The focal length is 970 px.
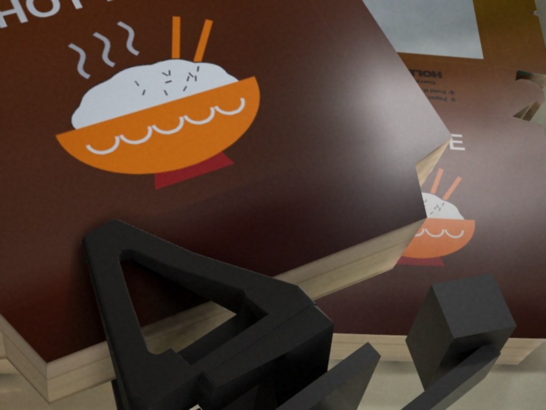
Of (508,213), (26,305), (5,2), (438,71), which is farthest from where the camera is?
(438,71)

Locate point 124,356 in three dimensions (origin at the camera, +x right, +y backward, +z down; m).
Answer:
(-0.045, -0.292, 0.046)

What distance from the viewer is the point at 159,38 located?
386 mm

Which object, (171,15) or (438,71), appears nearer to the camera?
(171,15)

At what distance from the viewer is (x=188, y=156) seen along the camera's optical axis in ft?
1.18

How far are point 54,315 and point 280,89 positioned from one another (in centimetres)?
12.8

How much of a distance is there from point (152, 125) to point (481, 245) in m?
0.32

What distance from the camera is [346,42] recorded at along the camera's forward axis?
40.1 centimetres

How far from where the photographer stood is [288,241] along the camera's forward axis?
0.35 metres

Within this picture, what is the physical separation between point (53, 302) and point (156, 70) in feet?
0.34

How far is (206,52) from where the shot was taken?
0.39 m

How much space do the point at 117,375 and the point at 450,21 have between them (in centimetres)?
48.9

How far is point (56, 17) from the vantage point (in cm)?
38.3

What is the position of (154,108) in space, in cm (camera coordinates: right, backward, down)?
(-4.5, -36.9, -3.7)

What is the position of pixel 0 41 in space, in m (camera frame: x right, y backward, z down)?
(-0.105, -0.372, -0.062)

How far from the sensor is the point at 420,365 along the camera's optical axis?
0.37 meters

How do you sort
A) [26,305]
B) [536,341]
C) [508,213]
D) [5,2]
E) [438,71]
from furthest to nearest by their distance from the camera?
1. [438,71]
2. [508,213]
3. [536,341]
4. [5,2]
5. [26,305]

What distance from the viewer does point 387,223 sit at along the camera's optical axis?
360mm

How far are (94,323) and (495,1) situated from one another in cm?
50.5

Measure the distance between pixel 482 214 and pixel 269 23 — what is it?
0.922 feet

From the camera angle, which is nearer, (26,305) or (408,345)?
(26,305)

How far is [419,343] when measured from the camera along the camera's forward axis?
1.194ft

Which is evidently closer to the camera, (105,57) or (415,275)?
(105,57)
